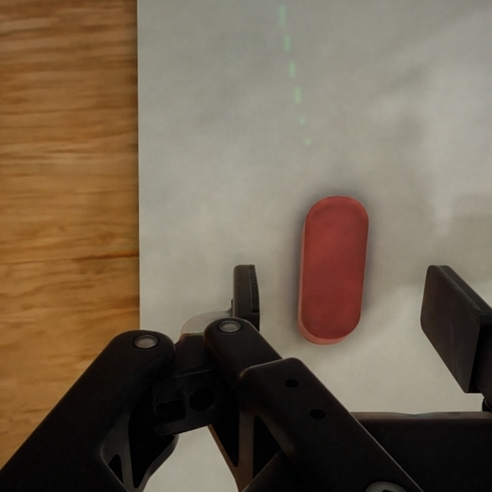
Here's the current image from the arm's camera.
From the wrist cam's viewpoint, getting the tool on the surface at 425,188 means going up.
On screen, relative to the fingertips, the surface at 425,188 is higher.
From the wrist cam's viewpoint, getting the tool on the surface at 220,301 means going down.
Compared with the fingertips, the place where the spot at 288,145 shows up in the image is higher.
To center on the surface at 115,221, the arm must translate left.
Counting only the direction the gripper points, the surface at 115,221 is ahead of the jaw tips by 53 mm.
